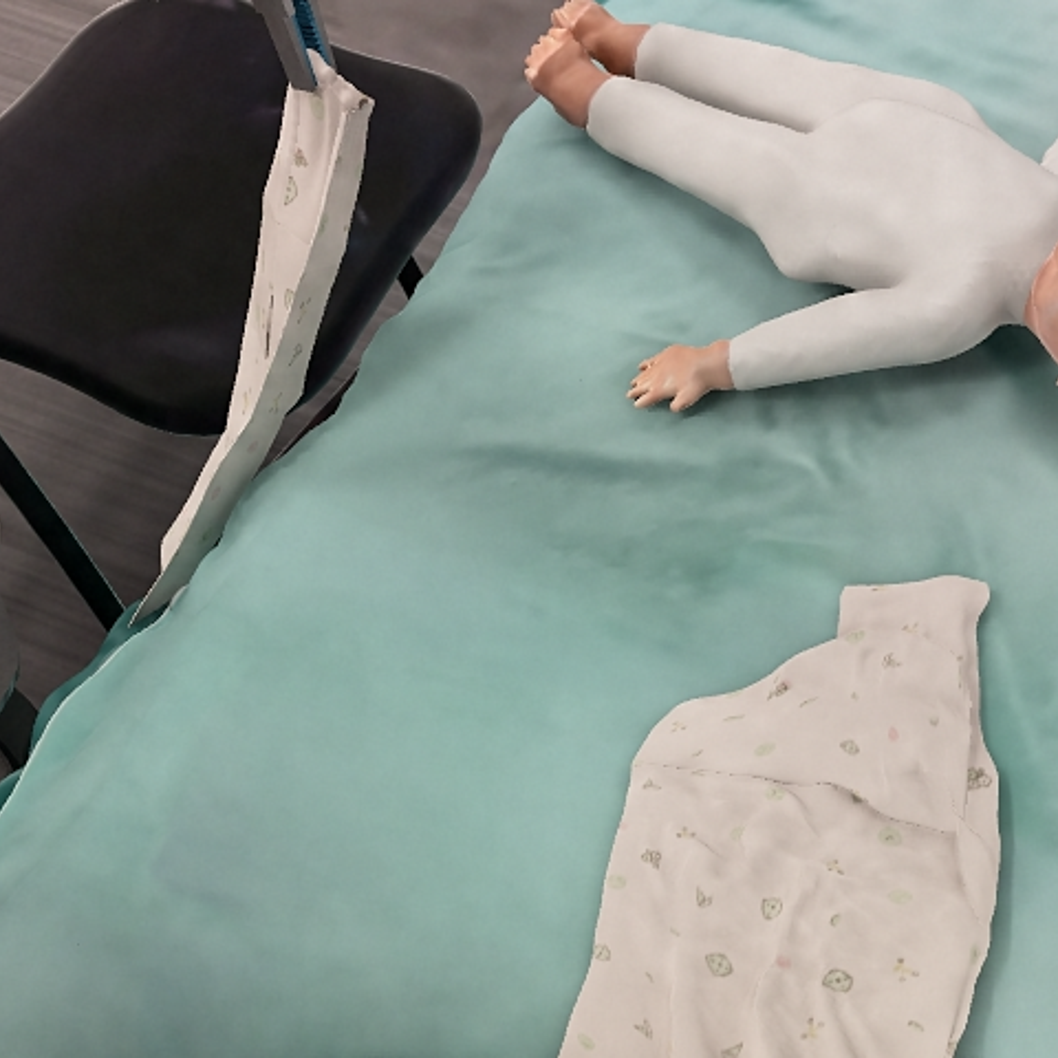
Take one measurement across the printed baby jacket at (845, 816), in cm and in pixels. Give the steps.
Actual size ≈ 19.7 cm
Edges: (622, 816), (996, 816)
Size in the image = 996 - 622 = 374 px
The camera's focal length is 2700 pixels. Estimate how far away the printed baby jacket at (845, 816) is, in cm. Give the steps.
Depth = focal length · actual size / size in the image = 2700 · 19.7 / 374 = 142.2 cm
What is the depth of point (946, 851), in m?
1.409
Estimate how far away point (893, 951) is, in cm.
137.0
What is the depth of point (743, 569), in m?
1.542
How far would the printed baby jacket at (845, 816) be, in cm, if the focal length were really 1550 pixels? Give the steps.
Depth = focal length · actual size / size in the image = 1550 · 19.7 / 374 = 81.6 cm
